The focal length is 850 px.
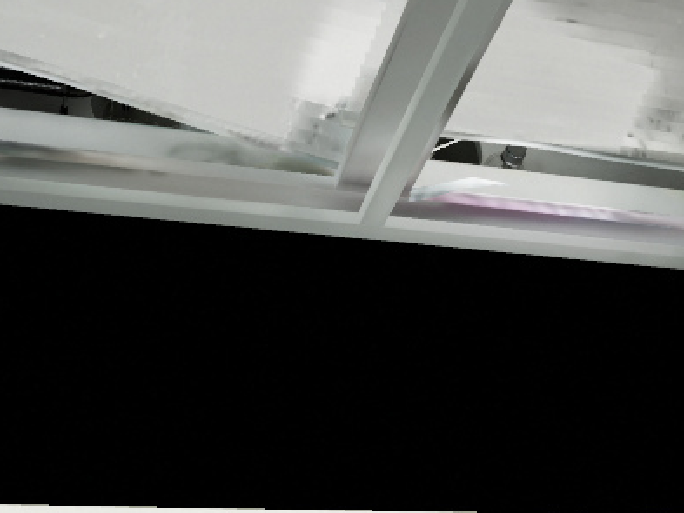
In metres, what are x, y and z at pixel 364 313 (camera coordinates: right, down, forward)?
(0.035, 0.089, 1.336)

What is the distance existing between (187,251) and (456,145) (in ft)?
2.343

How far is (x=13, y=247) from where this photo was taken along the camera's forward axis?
1116 millimetres

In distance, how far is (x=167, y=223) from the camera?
1104mm

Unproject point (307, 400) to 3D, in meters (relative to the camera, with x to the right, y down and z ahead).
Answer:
(-0.064, 0.264, 1.569)

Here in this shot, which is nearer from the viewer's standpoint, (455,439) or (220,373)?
(220,373)

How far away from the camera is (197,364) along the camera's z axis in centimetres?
142.0

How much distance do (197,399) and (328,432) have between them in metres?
0.299

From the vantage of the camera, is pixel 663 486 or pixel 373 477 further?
pixel 663 486

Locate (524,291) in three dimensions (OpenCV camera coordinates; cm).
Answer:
(28.0, 5.3, 132.3)

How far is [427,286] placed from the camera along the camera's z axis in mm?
1286

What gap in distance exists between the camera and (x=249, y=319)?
1.317 meters

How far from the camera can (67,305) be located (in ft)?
4.066

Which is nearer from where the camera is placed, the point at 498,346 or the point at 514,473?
the point at 498,346

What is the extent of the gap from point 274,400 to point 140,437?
0.288 metres

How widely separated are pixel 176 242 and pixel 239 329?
248 millimetres

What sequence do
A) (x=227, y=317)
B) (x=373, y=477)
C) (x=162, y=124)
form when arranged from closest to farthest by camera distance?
(x=227, y=317), (x=162, y=124), (x=373, y=477)

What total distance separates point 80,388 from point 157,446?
0.279 metres

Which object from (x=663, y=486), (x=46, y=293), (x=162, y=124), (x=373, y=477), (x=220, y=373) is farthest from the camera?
(x=663, y=486)

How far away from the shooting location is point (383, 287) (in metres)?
1.279

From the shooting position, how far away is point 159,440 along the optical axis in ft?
5.434

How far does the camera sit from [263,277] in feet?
4.025

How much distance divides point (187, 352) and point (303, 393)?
0.853ft
